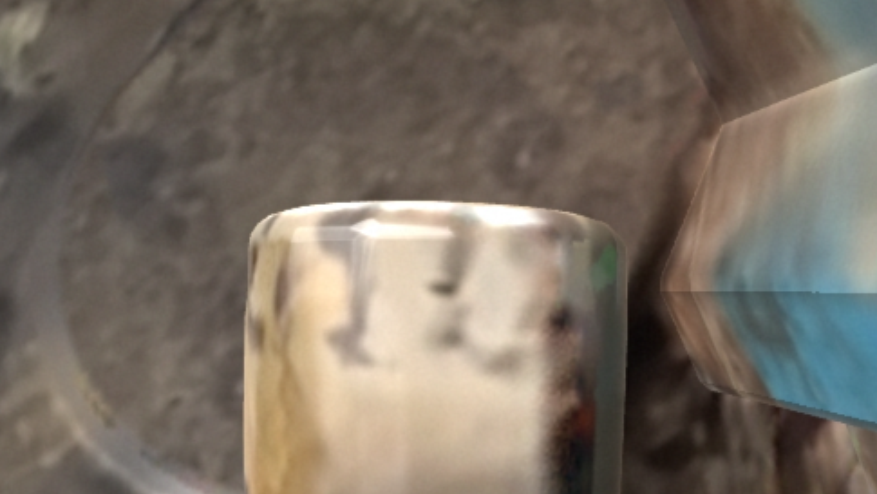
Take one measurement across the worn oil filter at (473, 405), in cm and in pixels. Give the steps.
True size ≈ 6.0 cm
Edge pixels: (244, 402), (623, 408)
Size in the image = √((623 - 244)² + (408 - 402)²) = 379 px
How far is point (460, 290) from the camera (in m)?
0.134
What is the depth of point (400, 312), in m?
0.135
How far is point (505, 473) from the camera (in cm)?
13.7
